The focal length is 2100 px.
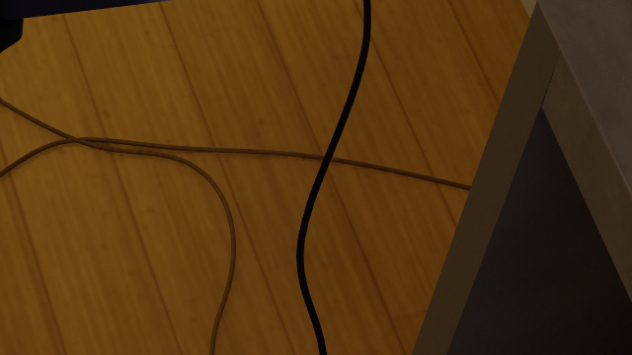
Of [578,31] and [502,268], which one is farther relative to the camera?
[502,268]

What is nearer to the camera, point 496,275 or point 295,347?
point 496,275

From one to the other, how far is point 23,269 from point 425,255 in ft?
1.700

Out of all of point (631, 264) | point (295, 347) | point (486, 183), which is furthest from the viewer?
point (295, 347)

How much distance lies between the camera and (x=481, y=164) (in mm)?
2177

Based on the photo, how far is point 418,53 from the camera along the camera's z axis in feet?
9.638

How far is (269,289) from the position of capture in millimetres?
2654

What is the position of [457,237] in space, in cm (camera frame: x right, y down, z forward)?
(15.3, 6.5, 227.2)

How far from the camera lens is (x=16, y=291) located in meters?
2.592

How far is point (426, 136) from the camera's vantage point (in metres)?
2.848

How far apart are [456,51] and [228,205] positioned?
1.445 ft

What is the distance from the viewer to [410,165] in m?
2.814

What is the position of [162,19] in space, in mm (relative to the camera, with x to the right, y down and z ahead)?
(-212, -219, 2901)

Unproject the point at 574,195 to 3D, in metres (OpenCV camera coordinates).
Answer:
(0.266, 0.019, 2.166)

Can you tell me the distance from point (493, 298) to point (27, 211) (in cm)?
68.3

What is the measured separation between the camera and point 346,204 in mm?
2756

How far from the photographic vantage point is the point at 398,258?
2.716 m

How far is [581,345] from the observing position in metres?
2.442

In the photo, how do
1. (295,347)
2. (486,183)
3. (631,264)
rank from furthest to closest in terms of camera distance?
(295,347) → (486,183) → (631,264)

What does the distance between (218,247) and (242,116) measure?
0.220 meters

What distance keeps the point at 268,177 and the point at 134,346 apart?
1.060 ft

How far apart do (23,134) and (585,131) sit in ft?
3.377

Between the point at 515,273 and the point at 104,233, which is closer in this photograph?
the point at 515,273
